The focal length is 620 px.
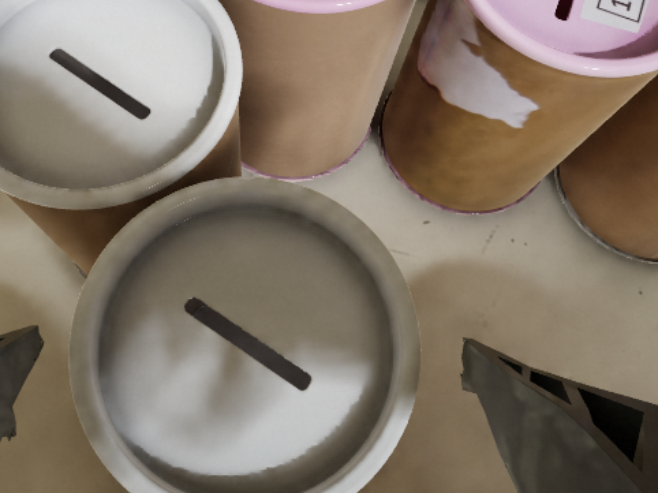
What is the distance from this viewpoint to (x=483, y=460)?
23.0 cm

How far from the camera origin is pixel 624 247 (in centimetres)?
25.5

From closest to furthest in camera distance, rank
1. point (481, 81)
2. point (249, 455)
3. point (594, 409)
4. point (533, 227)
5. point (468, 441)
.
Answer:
point (594, 409) → point (249, 455) → point (481, 81) → point (468, 441) → point (533, 227)

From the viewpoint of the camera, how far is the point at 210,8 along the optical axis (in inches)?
5.88

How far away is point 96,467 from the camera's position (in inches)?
8.38

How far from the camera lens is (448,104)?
0.198 m

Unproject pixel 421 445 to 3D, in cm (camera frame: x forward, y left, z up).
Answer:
(22.9, -3.2, -7.1)

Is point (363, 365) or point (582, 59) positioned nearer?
point (363, 365)

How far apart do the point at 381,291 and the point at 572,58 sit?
7.7 cm

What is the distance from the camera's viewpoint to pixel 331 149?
234 mm

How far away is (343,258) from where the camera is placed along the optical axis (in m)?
0.142

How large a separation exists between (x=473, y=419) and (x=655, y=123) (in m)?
0.118

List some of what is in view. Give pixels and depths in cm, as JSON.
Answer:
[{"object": "brown tube", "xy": [503, 126], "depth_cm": 19.1}]

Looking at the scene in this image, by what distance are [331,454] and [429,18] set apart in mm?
132

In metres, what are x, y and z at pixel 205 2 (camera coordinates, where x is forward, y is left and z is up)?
(0.150, 0.031, 0.062)

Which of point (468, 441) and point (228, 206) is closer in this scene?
point (228, 206)

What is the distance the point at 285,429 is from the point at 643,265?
18.9 centimetres

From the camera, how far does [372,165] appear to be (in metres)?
0.259
